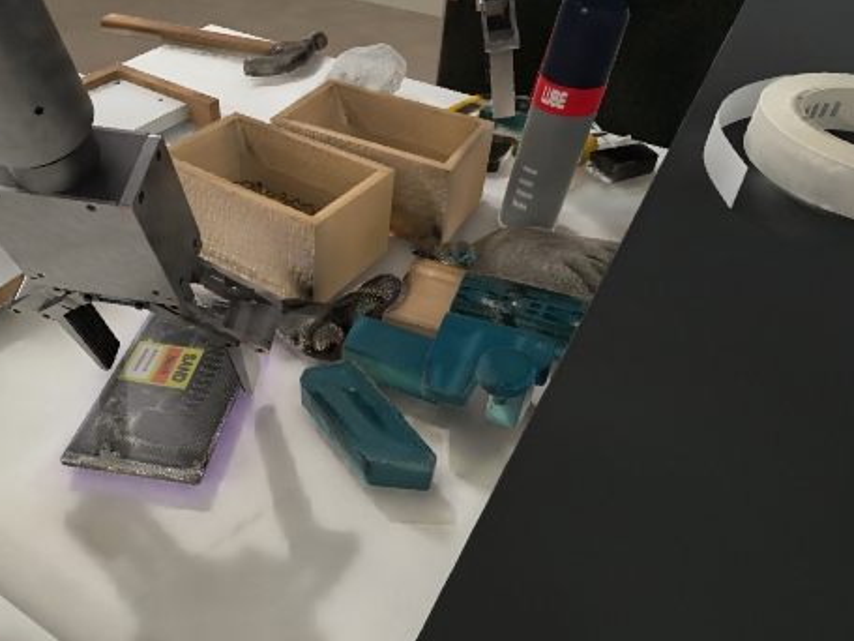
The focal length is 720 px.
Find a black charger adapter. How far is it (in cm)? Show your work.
Location: (622, 158)
Endpoints: (586, 169), (659, 157)
Size in pixels = √((659 − 586)² + (169 − 157)²) = 74 px
Actual size ≈ 7.1 cm
Depth = focal length × actual size ÷ size in pixels = 720 × 7.1 ÷ 74 = 69.1 cm
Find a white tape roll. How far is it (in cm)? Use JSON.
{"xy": [787, 111], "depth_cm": 35.3}
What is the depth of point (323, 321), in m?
0.522
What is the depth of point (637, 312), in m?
0.273
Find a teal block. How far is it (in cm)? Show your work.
Location: (377, 437)
Endpoints: (314, 367), (419, 490)
Size in pixels = √((419 − 314)² + (490 − 367)²) = 162 px
Actual size ≈ 10.6 cm
Depth = focal length × actual size ÷ size in pixels = 720 × 10.6 ÷ 162 = 47.1 cm
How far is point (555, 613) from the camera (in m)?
0.183
